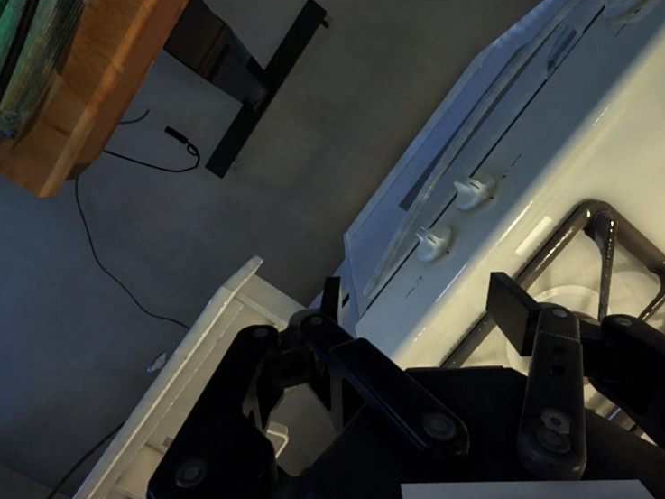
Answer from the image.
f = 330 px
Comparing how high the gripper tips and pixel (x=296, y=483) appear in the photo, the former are higher.
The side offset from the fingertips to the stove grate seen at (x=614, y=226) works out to 207 mm right.
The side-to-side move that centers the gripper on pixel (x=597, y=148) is 202 mm right.
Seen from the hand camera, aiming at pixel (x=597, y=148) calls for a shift up.
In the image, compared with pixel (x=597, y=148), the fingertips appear lower.
